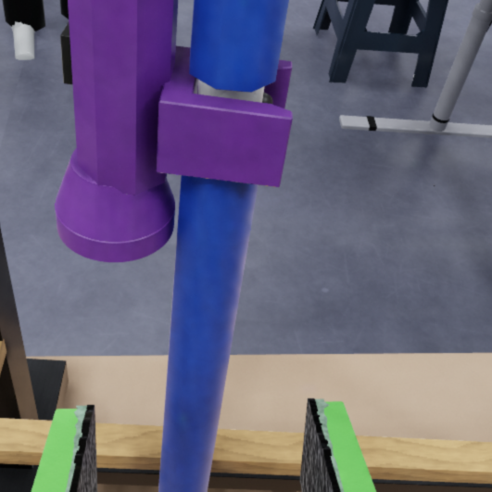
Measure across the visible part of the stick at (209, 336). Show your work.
Physical size: about 1.6 cm
Endpoints: (169, 333), (232, 338)
Apparent size = sqrt((232 - 169)^2 + (338 - 333)^2) = 63 px
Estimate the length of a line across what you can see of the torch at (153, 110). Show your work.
Physical size: about 4.1 cm
Endpoints: (74, 108), (292, 115)
Apparent size = sqrt((292 - 74)^2 + (115 - 108)^2) = 218 px
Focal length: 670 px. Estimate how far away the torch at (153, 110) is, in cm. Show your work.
Depth = focal length * physical size / apparent size = 670 * 4.1 / 218 = 12.6 cm
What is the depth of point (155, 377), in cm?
40.3
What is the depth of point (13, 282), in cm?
153.6
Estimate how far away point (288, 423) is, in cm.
39.5
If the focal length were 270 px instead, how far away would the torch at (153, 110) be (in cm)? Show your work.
Depth = focal length * physical size / apparent size = 270 * 4.1 / 218 = 5.1 cm
